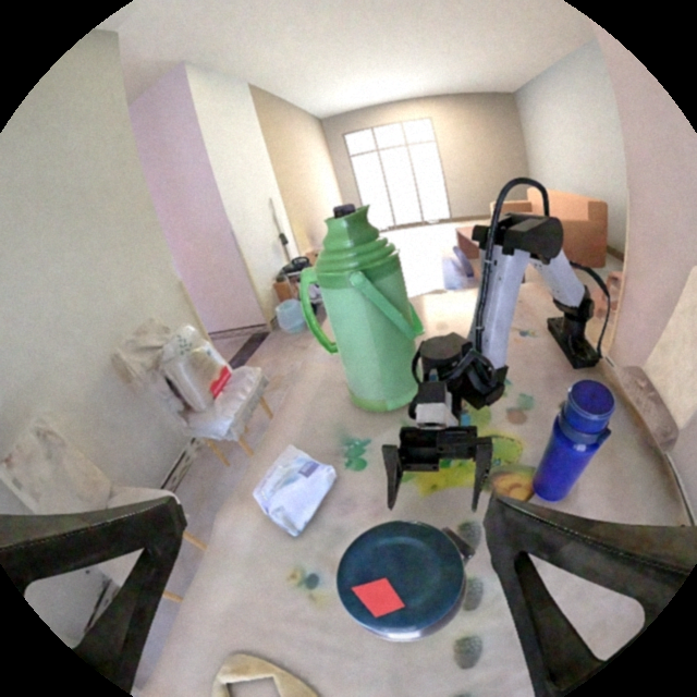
For the blue drink container near (561,473) versus the white tissue pack near (294,468), the deeper object is the white tissue pack.
The green thermos near (383,308) is at a depth of 44.0 centimetres.
The spot at pixel (598,464) sits 30.4 centimetres from the camera.
The spot at pixel (464,383) lies at roughly 40.5 centimetres from the camera.
The real-world distance between the blue drink container near (561,473) and the white tissue pack near (294,468) is approximately 38.8 centimetres.
The estimated depth of the spot at pixel (455,607) from the camera is 11.4 centimetres.
